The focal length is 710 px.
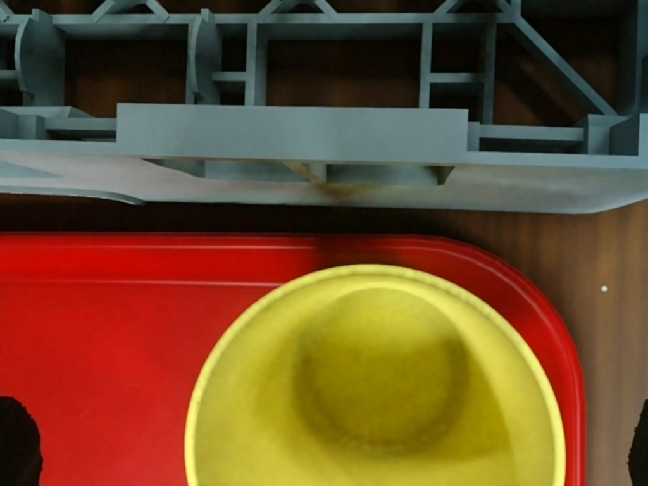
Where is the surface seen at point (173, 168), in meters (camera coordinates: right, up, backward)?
(-0.034, 0.017, -0.160)

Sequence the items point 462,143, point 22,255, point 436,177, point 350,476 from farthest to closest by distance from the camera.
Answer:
point 22,255 → point 350,476 → point 436,177 → point 462,143

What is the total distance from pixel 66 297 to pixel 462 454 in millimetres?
137

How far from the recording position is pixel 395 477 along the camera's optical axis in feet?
0.68

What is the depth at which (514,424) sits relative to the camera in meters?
0.17

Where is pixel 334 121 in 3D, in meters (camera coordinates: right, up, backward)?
(0.002, 0.022, -0.129)

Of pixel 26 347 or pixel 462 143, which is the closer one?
pixel 462 143

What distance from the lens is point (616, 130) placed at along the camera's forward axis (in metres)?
0.14

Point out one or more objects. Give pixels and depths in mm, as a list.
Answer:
- grey dishwasher rack (366,151): 128 mm

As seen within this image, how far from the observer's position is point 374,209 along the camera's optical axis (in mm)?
230

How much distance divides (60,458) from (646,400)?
0.20 metres

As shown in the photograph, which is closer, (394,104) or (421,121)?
(421,121)

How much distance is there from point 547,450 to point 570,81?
0.11 meters

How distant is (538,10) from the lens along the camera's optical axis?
0.22m

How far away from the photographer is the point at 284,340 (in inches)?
7.78

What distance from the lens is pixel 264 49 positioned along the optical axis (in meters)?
0.23

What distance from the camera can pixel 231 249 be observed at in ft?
0.71
